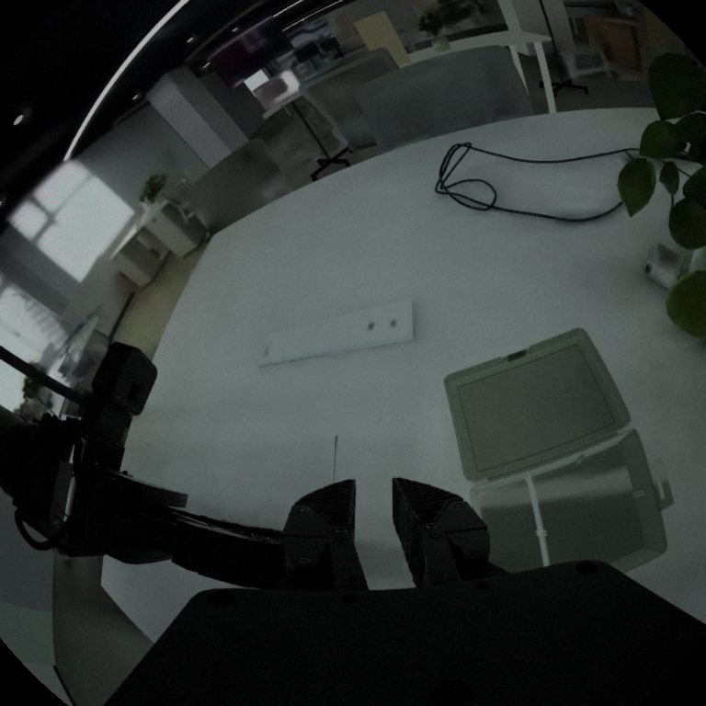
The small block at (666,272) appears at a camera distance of 22.9 cm.
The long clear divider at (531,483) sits 20.9 cm from the camera.
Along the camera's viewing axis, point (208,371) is 58.1 cm out.
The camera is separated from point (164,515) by 15.6 cm.
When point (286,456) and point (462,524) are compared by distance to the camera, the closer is point (462,524).
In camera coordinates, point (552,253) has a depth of 35.1 cm.
